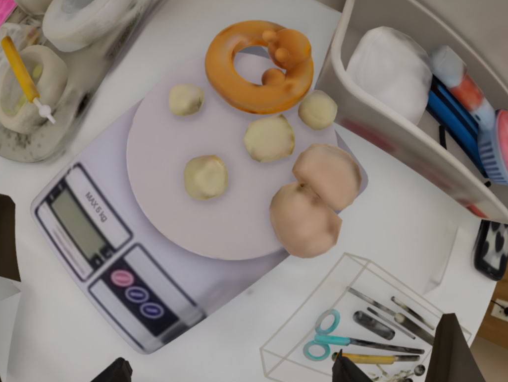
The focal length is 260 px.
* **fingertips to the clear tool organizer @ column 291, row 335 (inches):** 2.6
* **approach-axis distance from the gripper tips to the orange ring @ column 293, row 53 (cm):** 7.8
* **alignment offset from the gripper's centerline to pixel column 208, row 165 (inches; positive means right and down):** (-0.5, -2.9)
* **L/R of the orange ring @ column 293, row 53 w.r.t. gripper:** right
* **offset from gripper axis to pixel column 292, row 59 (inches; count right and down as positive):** (+1.3, -5.1)
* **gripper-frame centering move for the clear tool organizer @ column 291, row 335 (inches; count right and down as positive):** (+1.4, +1.1)
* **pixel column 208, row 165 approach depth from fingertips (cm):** 5.9
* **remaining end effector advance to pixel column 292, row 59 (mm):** 80
